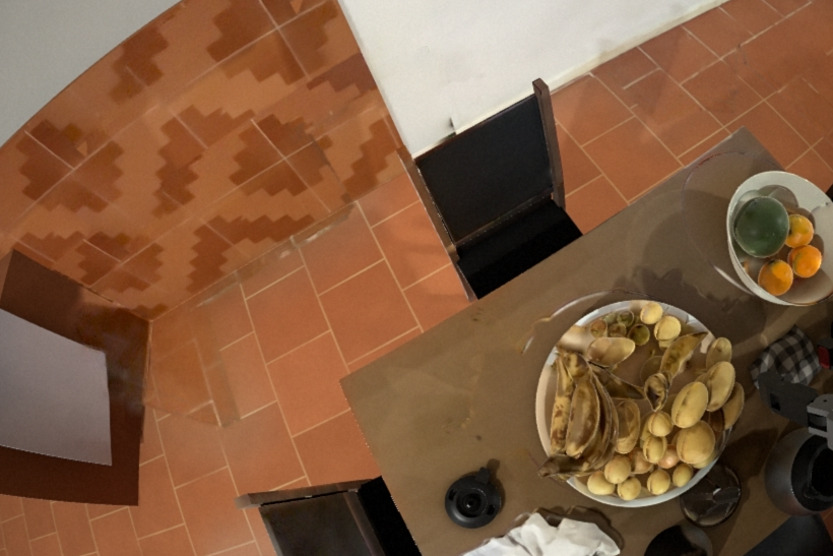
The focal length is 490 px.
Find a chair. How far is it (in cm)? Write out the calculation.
Location: (500, 200)
Edges: (432, 225), (561, 163)
Span in pixels = √((561 − 432)² + (225 − 163)²) = 143 px
Physical span ≈ 31.8 cm
Distance from the camera = focal length × physical span / span in pixels = 490 × 31.8 / 143 = 109.0 cm
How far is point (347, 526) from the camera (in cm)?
80.0
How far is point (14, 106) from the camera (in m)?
0.94
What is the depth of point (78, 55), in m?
0.95
